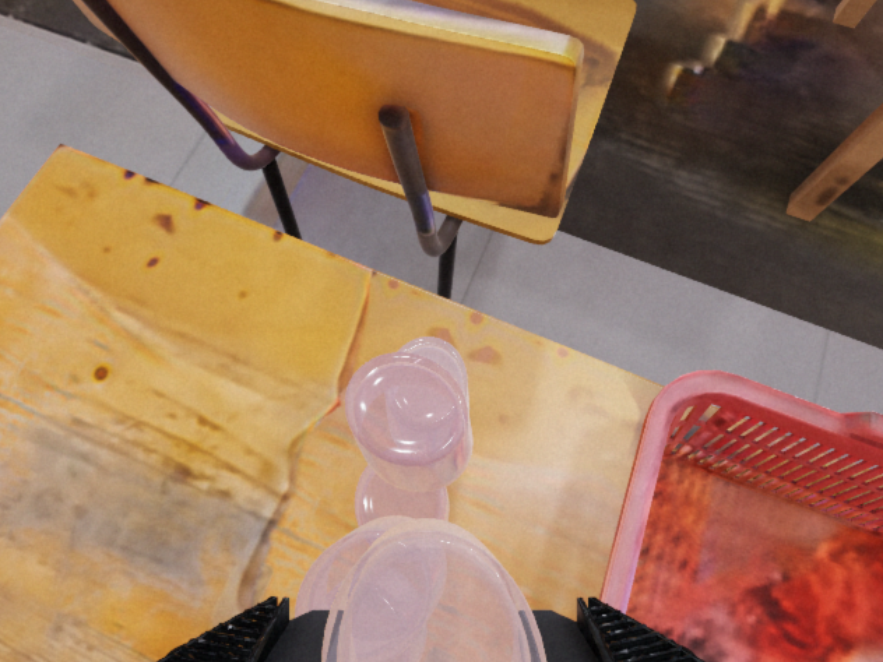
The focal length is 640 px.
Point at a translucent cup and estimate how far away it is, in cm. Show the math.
Location: (386, 393)
Edge pixels: (356, 439), (466, 403)
Apparent size = √((466 - 356)² + (439 - 403)²) = 116 px
True size ≈ 4.8 cm
Depth = focal length · true size / apparent size = 640 · 4.8 / 116 = 26.5 cm
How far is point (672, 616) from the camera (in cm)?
39.2
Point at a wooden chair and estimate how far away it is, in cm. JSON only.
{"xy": [470, 35], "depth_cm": 32.0}
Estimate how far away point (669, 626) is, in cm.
39.0
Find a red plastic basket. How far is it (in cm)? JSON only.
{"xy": [714, 560], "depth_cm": 40.4}
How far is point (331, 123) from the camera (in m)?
0.420
